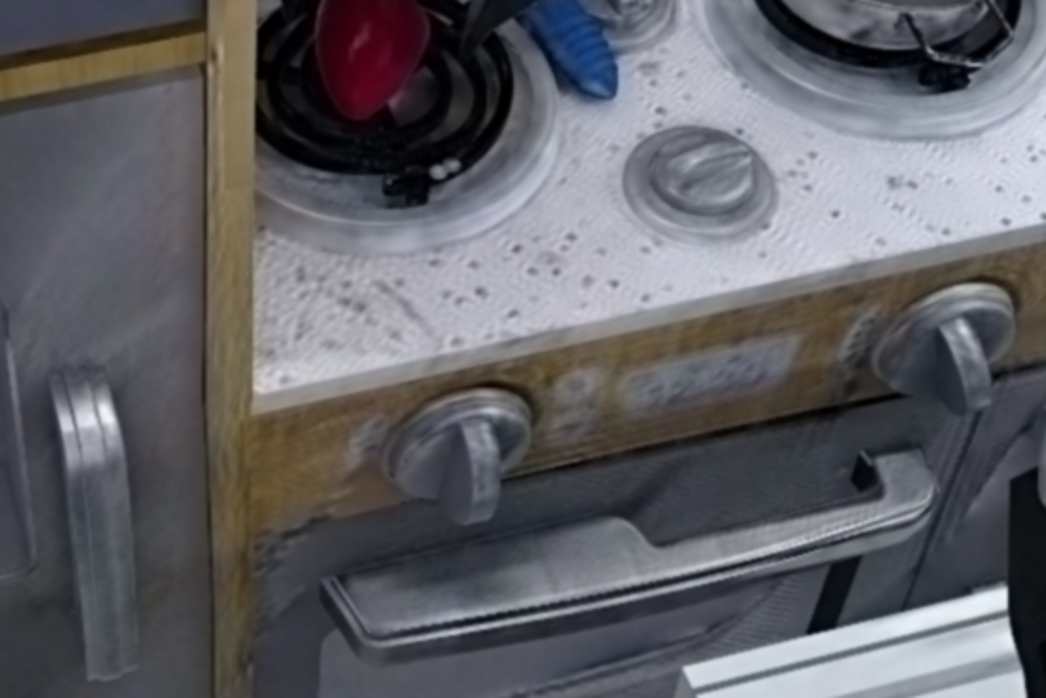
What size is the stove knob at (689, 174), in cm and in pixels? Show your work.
Actual size ≈ 3.6 cm
Opposite edges: (650, 174), (752, 174)
Size in the image = 752 - 650 = 102 px
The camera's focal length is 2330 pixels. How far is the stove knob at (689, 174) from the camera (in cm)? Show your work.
Depth = focal length · actual size / size in the image = 2330 · 3.6 / 102 = 82.2 cm
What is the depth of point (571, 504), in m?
0.892
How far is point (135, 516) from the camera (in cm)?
81.8
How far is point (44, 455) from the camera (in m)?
0.775
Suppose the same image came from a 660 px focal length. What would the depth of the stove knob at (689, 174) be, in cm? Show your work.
Depth = focal length · actual size / size in the image = 660 · 3.6 / 102 = 23.3 cm
